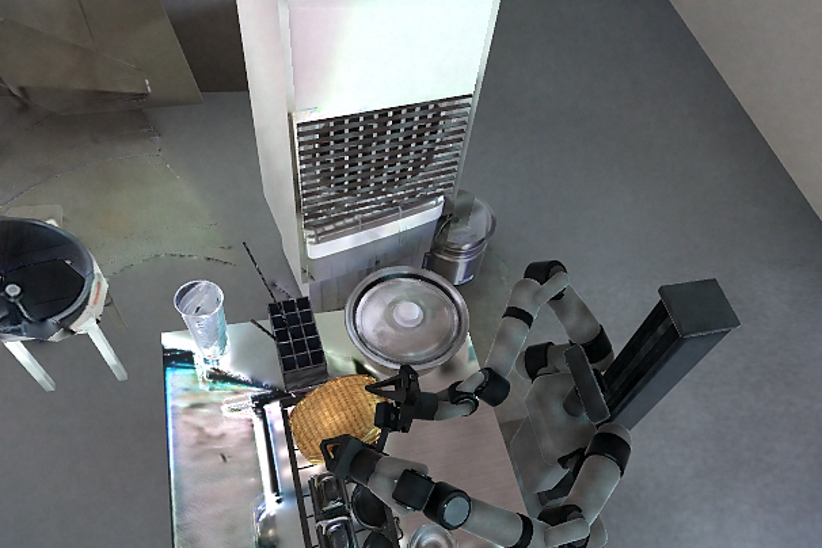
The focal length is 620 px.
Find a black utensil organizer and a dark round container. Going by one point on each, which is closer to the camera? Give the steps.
Black utensil organizer: pixel (300, 316), depth ≈ 141.2 cm
Dark round container: pixel (69, 284), depth ≈ 182.7 cm
Compare the depths: 141.2 < 182.7
Closer to the camera: black utensil organizer
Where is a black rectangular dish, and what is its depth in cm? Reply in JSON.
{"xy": [334, 543], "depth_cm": 114.4}
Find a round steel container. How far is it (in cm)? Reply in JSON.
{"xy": [426, 277], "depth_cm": 149.6}
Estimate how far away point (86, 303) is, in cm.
185.4
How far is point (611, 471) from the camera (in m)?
1.265
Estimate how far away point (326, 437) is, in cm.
113.1
